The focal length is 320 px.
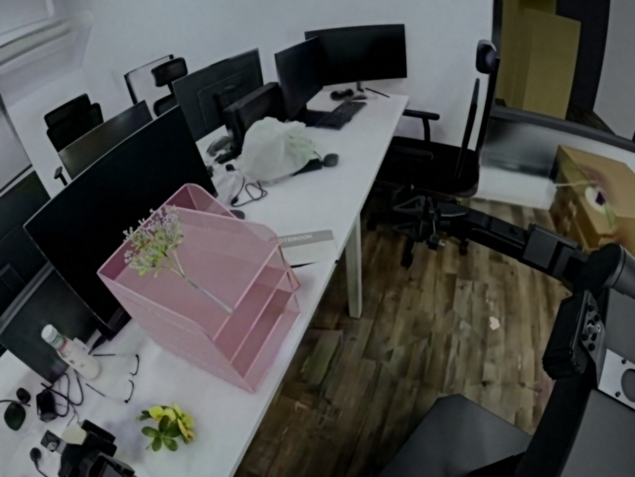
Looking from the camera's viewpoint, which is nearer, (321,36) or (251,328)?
(251,328)

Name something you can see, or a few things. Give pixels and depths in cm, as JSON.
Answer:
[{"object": "artificial flower sprig", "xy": [153, 251], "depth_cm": 53.8}, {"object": "monitor", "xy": [374, 53], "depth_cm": 170.0}, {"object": "chair", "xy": [419, 164], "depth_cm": 164.1}]

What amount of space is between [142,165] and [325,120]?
1098mm

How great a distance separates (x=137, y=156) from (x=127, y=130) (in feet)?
1.410

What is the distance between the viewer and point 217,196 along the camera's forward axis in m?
0.980

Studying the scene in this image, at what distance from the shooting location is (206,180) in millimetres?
928

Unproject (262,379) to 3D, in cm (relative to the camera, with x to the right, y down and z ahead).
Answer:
(-11.9, 30.3, 62.6)

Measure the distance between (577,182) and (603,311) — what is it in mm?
1827

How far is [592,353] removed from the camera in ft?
0.638

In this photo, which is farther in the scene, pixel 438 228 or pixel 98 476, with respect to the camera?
pixel 438 228

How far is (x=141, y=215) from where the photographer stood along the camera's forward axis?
2.327ft

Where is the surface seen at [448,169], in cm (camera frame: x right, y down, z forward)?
(70.8, -37.2, 158.2)

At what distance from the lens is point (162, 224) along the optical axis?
591 mm

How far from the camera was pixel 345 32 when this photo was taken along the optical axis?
1.601 meters

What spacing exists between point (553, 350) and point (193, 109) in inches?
59.41

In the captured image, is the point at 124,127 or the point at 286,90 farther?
the point at 286,90

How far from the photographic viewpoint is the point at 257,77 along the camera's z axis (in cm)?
153.8

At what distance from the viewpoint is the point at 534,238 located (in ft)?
2.127
